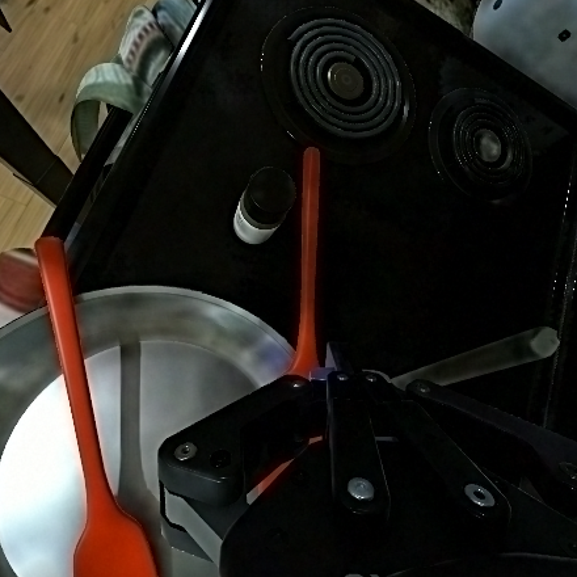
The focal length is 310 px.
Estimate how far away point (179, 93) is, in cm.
32.4
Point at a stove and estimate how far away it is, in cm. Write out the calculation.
Position in the image: (279, 93)
Opposite edges: (276, 25), (399, 148)
Span in pixels = sqrt((399 - 276)^2 + (148 - 25)^2) = 174 px
Physical span: about 20.6 cm
Distance = focal length * physical span / span in pixels = 310 * 20.6 / 174 = 36.7 cm
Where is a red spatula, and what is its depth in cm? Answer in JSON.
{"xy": [100, 571], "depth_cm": 23.6}
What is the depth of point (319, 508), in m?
0.07
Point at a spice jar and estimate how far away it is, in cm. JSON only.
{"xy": [257, 209], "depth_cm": 24.3}
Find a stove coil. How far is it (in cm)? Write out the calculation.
Position in the image: (502, 119)
Opposite edges: (459, 116), (517, 175)
Span in pixels = sqrt((517 - 459)^2 + (175 - 116)^2) = 83 px
Physical span: about 11.6 cm
Distance = focal length * physical span / span in pixels = 310 * 11.6 / 83 = 43.3 cm
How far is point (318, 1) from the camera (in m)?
0.39
